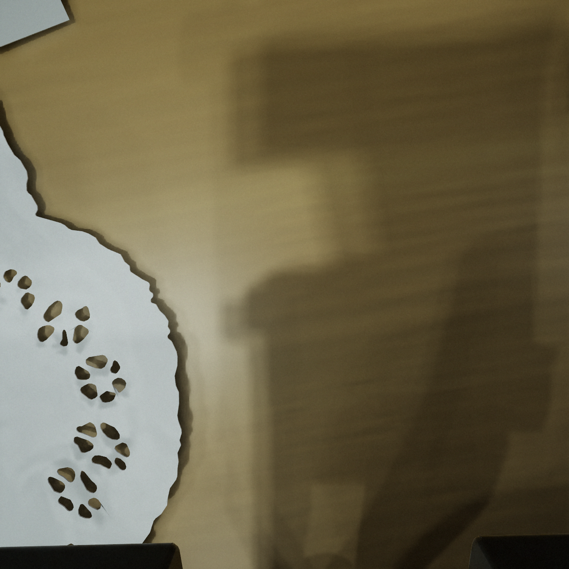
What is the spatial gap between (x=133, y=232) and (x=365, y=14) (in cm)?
7.6

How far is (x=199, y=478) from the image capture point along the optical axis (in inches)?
5.15

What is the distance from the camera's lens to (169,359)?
0.122 metres

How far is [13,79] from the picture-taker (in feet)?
0.396

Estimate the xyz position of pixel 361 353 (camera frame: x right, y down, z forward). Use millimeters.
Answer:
(19, 17, 127)

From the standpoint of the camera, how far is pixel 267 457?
0.130m

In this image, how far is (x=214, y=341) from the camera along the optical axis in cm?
12.7

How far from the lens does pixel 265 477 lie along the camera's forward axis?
0.429 feet

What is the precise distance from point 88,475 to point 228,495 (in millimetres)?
36

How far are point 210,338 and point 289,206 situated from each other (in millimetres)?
38

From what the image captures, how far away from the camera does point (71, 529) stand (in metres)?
0.129

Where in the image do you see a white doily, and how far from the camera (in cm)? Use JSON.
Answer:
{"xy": [143, 357], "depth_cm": 12.3}

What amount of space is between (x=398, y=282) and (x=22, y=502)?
0.367 feet

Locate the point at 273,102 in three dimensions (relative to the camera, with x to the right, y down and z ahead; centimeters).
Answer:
(-0.3, -4.4, 12.1)

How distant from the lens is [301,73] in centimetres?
12.0
